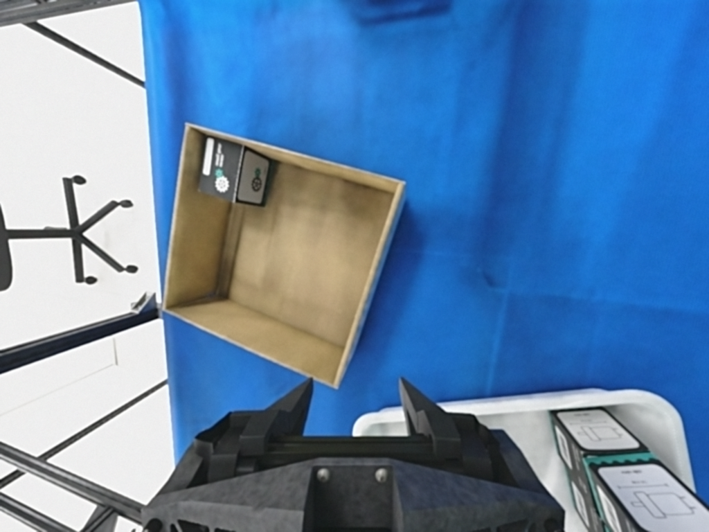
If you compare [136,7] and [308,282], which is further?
[136,7]

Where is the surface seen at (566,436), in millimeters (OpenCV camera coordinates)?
(202, 162, 221)

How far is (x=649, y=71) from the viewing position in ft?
0.648

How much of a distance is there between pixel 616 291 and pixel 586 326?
0.043 metres

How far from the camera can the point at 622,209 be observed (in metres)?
0.215

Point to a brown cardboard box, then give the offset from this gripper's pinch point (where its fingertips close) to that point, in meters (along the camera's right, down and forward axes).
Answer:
[307,301], offset (-0.062, -0.052, 0.112)

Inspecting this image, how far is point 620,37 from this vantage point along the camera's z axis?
19.9cm

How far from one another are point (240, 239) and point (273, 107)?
16.8 cm

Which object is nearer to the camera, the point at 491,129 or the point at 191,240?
the point at 491,129

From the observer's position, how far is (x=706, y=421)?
0.224 meters

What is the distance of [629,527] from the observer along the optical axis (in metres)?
0.159

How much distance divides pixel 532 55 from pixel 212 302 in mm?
442

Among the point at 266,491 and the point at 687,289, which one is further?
the point at 687,289

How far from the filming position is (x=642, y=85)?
200 mm

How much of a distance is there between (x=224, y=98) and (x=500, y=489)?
0.417 meters

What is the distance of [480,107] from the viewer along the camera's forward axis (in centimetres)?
23.0

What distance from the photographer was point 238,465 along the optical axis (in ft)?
0.326

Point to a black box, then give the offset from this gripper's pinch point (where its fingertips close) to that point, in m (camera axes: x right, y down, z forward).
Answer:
[234, 166], offset (-0.125, -0.201, 0.047)

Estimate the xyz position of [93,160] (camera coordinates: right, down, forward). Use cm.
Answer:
(-147.8, -59.9, 131.9)
